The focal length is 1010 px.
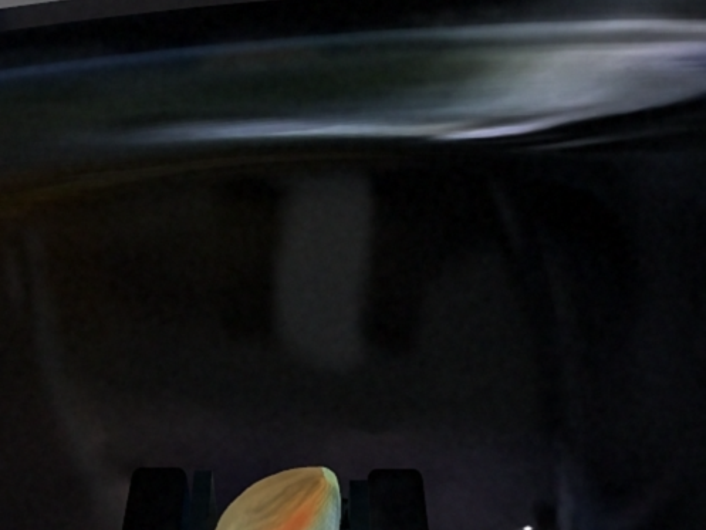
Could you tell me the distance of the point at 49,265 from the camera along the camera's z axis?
131mm

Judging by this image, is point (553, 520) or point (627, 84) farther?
point (553, 520)

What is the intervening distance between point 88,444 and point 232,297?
0.04m

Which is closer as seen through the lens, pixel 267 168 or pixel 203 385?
pixel 267 168

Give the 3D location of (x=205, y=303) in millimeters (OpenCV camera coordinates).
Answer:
(-20, 5, 133)

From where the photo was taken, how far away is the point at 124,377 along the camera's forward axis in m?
0.14

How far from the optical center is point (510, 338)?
0.439ft

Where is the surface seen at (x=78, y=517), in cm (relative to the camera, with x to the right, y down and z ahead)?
(-4.1, 3.8, 15.0)

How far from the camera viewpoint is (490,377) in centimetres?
13.8

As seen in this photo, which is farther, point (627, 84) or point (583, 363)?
point (583, 363)

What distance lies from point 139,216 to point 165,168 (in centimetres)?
1.3

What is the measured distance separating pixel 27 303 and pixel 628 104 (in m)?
0.09

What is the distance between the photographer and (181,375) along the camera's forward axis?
140 mm

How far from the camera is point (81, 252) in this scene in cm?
13.0

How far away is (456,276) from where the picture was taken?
12.9 cm

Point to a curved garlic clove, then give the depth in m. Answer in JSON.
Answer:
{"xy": [272, 520], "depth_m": 0.107}

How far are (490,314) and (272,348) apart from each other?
0.098 feet

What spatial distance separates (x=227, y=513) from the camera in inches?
4.37
